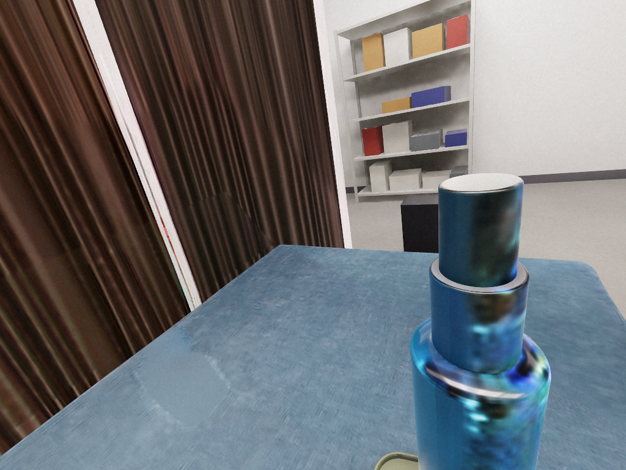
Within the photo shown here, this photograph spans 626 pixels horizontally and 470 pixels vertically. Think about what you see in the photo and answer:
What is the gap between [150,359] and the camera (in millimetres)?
407

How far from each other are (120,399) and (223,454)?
0.176 meters

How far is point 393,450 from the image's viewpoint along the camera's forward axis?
24.2 cm

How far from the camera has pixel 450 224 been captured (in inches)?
2.94

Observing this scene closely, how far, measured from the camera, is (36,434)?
323 millimetres

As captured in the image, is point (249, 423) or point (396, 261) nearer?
point (249, 423)

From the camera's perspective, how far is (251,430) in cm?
28.1

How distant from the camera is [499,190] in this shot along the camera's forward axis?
0.066 m

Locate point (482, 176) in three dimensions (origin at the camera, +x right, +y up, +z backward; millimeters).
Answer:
(47, 16, -78)

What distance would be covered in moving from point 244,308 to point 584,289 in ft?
1.627

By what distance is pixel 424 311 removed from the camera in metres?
0.395

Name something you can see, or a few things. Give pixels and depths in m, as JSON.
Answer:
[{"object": "blue bottle", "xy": [463, 358], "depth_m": 0.084}]

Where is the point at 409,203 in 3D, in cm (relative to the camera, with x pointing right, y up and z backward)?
(60.7, 19.8, -177.5)

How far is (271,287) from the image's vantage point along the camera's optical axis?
53.1 cm

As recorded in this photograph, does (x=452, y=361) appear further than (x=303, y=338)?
No

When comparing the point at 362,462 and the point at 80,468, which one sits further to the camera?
the point at 80,468

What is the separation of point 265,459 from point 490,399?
0.253 metres

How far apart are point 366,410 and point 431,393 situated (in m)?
0.227
